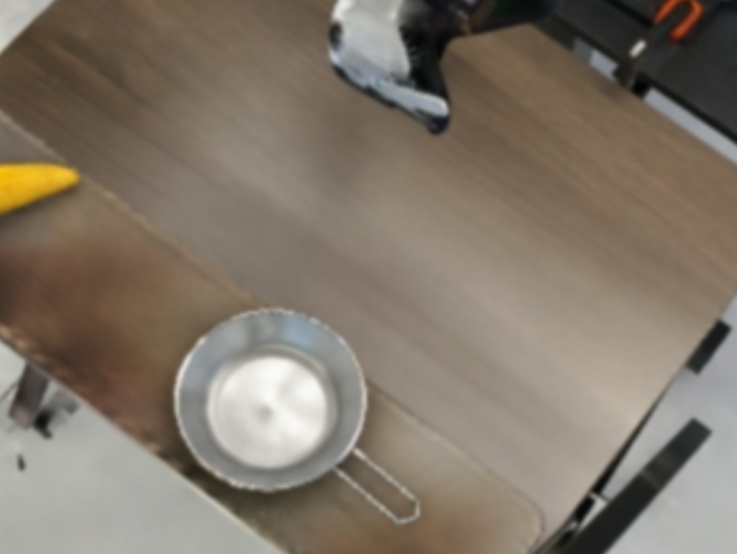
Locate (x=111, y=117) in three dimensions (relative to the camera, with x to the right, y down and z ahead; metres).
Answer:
(-0.219, -0.136, 1.646)

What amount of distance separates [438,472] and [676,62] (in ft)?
1.61

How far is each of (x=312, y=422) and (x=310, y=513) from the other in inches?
2.69

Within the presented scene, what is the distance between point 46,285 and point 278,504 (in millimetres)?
242

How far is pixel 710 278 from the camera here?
5.262ft

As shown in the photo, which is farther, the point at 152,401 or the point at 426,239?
the point at 426,239

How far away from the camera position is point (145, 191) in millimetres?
1619

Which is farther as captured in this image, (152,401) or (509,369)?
(509,369)

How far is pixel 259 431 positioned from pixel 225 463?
0.123 feet

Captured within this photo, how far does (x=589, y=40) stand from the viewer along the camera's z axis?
1695 mm

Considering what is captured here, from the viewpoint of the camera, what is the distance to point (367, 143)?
1.65 m

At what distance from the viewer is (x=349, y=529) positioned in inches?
54.14

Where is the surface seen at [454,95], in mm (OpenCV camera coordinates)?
(75, -158, 1666)

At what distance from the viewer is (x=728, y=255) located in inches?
63.50

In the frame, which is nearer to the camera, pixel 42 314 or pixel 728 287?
pixel 42 314

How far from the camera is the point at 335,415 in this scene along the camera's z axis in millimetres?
1405

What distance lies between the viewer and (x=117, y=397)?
4.624 ft
